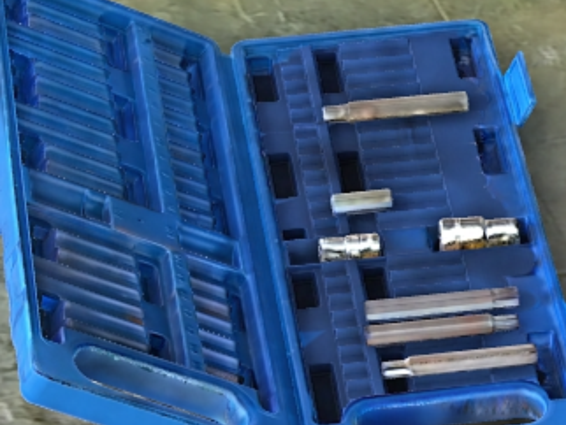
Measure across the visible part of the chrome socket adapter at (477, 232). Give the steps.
Real size ≈ 4.0 cm
Edges: (439, 234), (520, 230)
Size in pixels = √((520 - 439)² + (234 - 230)²) = 81 px
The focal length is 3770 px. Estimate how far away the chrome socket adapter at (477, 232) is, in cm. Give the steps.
Depth = focal length · real size / size in pixels = 3770 · 4.0 / 81 = 186.2 cm
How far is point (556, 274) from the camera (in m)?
1.842
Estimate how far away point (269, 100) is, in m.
1.961
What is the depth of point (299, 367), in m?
1.785
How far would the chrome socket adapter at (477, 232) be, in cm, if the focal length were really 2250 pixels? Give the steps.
Depth = focal length · real size / size in pixels = 2250 · 4.0 / 81 = 111.1 cm
